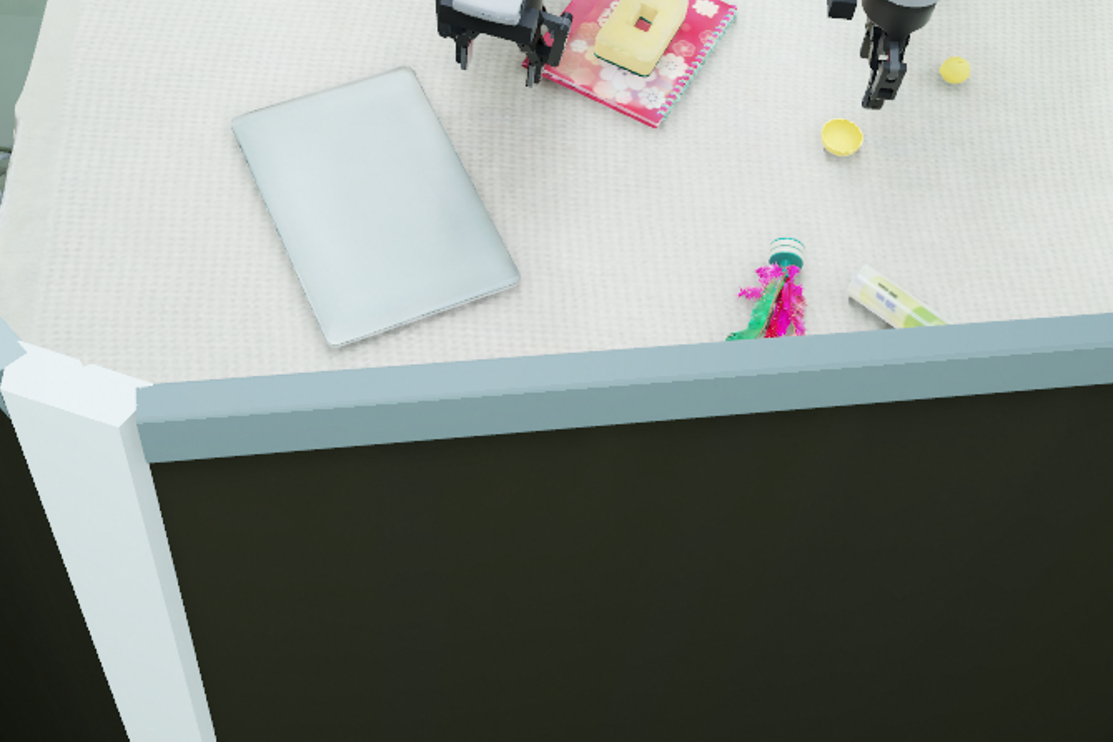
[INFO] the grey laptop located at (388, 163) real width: 0.21 m
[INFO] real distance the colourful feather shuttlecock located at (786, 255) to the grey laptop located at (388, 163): 0.43 m
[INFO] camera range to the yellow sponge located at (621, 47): 1.95 m
